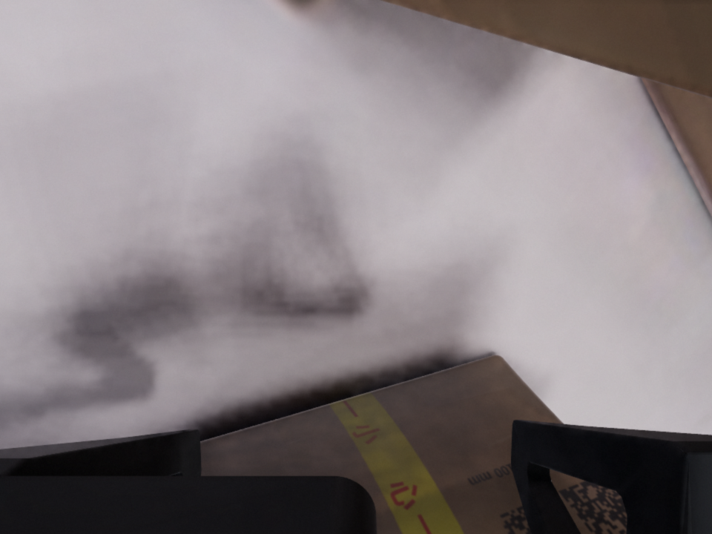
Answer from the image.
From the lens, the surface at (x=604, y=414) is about 324 mm away.
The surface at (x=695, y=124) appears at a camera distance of 191 mm.
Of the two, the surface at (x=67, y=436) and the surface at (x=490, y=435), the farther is the surface at (x=490, y=435).
